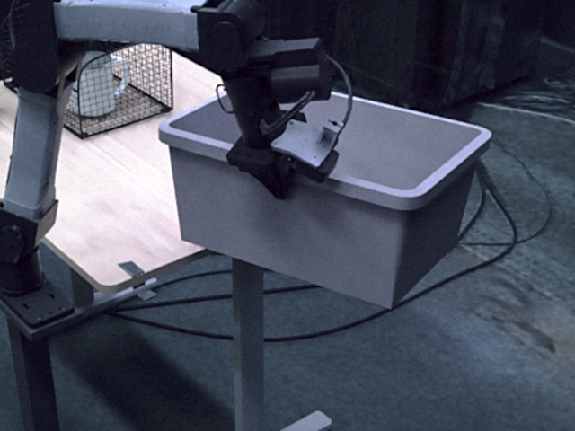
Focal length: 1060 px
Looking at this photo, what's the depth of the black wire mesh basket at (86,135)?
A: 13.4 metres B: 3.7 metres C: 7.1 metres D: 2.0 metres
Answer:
D
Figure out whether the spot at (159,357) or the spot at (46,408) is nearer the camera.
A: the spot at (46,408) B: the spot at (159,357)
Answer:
A
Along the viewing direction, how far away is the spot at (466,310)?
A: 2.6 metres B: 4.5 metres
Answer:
A
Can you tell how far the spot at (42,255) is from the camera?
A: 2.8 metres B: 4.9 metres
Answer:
A
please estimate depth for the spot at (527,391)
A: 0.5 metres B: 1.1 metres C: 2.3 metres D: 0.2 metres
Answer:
C
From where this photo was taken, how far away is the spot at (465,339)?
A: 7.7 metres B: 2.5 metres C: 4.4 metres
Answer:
B
